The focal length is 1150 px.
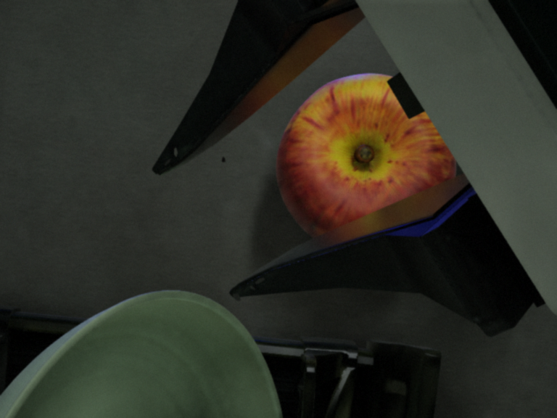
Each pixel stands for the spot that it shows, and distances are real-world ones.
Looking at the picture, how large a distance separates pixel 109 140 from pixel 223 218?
0.058m

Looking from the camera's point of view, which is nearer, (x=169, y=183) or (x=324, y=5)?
(x=324, y=5)

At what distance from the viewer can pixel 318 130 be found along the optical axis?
0.431 m

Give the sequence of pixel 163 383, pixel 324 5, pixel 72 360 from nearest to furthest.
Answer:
pixel 324 5 → pixel 72 360 → pixel 163 383

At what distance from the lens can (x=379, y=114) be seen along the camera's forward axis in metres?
0.431

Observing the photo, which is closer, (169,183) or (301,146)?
(301,146)

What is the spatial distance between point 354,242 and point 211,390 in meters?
0.182

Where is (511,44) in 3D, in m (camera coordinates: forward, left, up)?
(0.159, -0.032, 0.023)

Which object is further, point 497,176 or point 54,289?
point 54,289

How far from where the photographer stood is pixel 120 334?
38.2 centimetres

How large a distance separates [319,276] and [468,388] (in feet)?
0.758

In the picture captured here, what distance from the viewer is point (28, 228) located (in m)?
0.480

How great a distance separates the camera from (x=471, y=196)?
25.0 cm

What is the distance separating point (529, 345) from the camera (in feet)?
1.618

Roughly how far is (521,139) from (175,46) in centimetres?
34.0

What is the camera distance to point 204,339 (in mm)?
415

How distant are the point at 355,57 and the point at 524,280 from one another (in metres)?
0.260

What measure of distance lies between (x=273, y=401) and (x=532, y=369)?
0.122m

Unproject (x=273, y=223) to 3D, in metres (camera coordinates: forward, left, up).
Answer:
(0.489, 0.002, -0.006)

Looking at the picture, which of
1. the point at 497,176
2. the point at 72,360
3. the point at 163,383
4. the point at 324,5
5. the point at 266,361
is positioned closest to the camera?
the point at 497,176

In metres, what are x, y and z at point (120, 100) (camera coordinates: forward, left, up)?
(0.487, 0.067, 0.046)

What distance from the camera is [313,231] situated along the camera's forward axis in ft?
1.460

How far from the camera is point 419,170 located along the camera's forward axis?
0.429 metres
